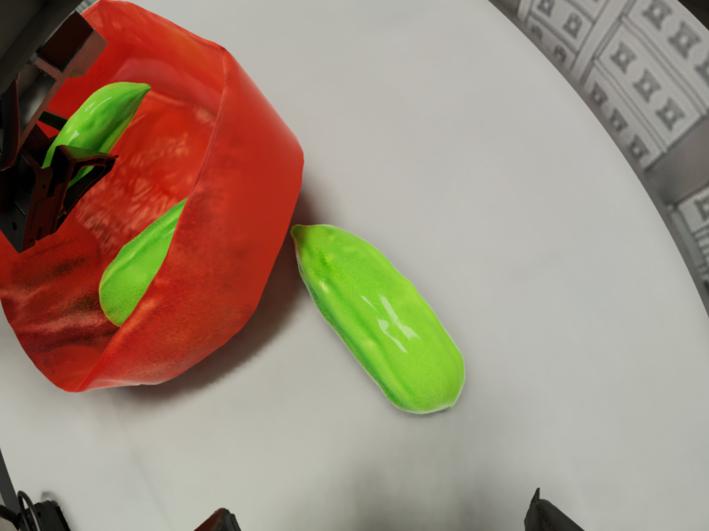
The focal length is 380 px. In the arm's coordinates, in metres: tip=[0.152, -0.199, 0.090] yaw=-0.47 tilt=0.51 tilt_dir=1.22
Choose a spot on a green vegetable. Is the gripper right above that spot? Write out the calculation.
Green vegetable: at (391, 339)
Going straight down, the gripper lands at: (397, 438)
Gap right in the picture ≈ -0.001 m
Gap up in the picture ≈ 0.055 m
Picture right, in the arm's axes = (cos(yaw), sin(yaw)) = (cos(-0.47), sin(-0.47)) = (0.892, -0.453)
Picture up, in the arm's axes = (-sin(yaw), cos(yaw)) = (0.453, 0.892)
Move = gap right × picture right + gap up × picture up = -0.001 × (0.892, -0.453) + 0.055 × (0.453, 0.892) = (0.024, 0.050) m
Goal = tip + move = (0.152, -0.199) + (0.024, 0.050) = (0.176, -0.149) m
Distance to move = √(0.024² + 0.050²) = 0.055 m
Lined up (within 0.02 m)? 0.055 ≥ 0.02, so no
